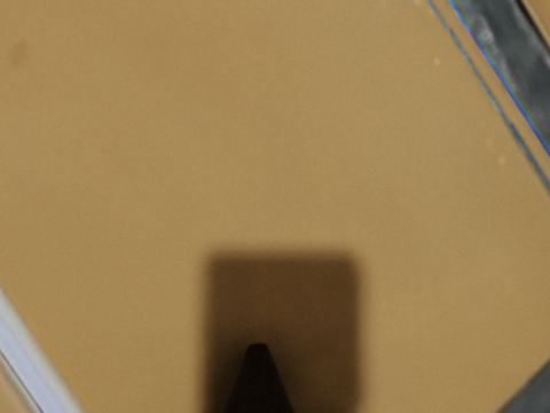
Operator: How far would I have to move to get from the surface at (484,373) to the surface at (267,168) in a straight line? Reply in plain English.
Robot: About 0.089 meters apart.
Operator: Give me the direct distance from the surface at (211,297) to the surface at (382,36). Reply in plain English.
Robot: 0.093 meters
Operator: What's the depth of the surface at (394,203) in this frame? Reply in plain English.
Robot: The camera is 0.130 meters from the surface at (394,203).
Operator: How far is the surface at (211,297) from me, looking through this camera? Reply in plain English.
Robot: The depth is 0.115 meters.
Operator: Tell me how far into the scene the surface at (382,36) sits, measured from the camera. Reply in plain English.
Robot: Around 0.134 meters.
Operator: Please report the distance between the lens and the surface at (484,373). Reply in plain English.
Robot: I'd say 0.132 meters.
